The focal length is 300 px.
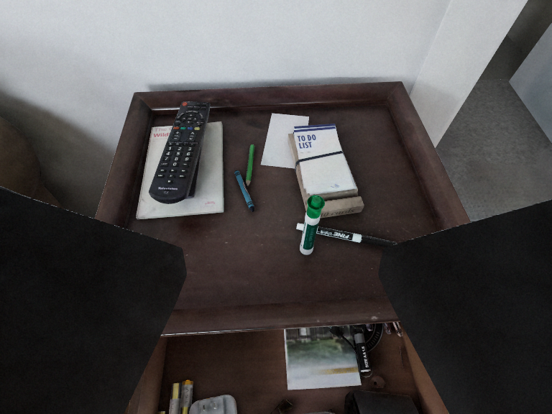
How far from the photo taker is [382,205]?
44.4cm

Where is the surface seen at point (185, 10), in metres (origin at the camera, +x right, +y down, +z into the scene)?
(-0.145, -0.314, 0.474)

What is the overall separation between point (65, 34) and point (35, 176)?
0.966 ft

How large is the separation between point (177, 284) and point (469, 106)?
189.3 centimetres

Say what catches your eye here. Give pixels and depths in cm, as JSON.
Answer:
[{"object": "black battery", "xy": [365, 364], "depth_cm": 41.4}, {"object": "green dry erase marker", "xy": [304, 249], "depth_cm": 39.0}, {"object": "black remote control", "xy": [187, 141], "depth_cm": 44.4}, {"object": "notepad", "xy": [322, 144], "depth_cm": 48.0}, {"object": "white paper card", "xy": [274, 154], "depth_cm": 49.8}]

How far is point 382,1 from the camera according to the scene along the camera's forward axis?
18.84 inches

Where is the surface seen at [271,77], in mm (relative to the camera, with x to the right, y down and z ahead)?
(-9, -253, 582)

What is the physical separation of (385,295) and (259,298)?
0.158 metres

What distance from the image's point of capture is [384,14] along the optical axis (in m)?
0.496

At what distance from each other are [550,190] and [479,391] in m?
1.659

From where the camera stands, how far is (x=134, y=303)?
0.067 m

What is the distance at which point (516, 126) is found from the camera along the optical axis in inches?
58.36

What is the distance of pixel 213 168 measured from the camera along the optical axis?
18.68 inches

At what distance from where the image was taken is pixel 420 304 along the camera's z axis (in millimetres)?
74

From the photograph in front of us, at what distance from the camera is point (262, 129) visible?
1.753ft

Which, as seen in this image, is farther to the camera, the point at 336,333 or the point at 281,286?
the point at 336,333

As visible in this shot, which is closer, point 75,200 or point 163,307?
point 163,307

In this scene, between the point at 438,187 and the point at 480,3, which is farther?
the point at 480,3
